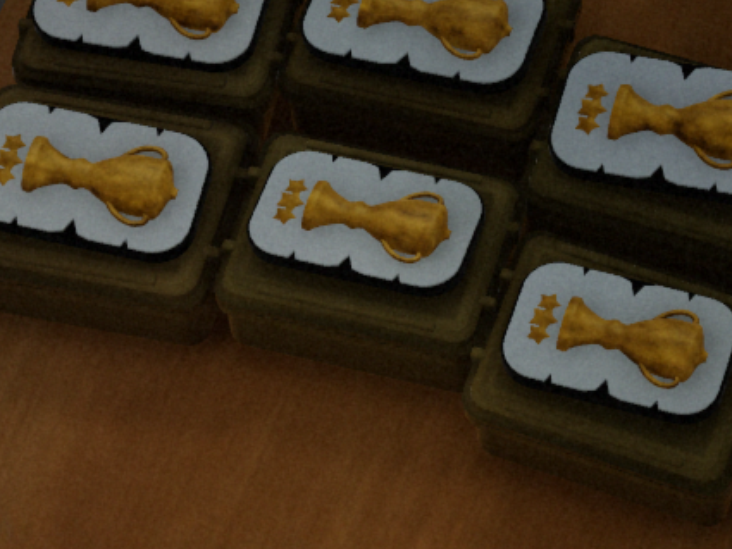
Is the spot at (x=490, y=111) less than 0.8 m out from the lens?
no
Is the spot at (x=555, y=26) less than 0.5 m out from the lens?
no
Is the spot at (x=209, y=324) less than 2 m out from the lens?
yes
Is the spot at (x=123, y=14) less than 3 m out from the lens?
yes
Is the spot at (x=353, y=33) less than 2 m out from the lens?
yes
